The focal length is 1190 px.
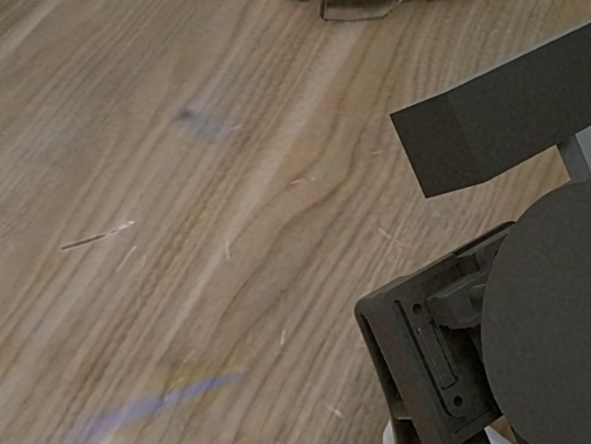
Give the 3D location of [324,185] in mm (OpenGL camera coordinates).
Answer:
(14, 18, -590)

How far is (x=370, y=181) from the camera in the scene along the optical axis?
1.951 ft

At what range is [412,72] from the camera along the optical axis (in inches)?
26.24

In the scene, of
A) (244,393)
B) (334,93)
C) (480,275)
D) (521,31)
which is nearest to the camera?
(480,275)

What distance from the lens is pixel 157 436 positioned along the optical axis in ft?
1.541

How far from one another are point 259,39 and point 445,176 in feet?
1.258

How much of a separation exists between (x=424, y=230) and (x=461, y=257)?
21.4 cm

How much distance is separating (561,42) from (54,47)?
0.403m

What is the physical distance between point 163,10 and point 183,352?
270 mm

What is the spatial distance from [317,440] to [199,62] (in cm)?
26.7

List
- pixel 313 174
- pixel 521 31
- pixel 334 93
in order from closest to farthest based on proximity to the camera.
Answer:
pixel 313 174 < pixel 334 93 < pixel 521 31

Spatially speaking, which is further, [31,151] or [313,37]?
[313,37]

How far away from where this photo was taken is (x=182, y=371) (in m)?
0.496

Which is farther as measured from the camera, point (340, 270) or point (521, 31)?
point (521, 31)

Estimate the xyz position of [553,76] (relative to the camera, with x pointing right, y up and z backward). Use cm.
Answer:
(6.8, 3.8, -32.2)

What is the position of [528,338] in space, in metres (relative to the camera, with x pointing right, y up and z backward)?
(0.050, -0.025, -0.258)

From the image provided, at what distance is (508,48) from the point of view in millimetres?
688

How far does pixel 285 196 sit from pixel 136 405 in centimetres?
14.8

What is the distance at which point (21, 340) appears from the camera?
0.503 m

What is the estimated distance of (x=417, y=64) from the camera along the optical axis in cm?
67.3

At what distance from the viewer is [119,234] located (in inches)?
21.89

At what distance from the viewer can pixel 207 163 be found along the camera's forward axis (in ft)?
1.964

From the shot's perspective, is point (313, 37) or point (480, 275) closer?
point (480, 275)
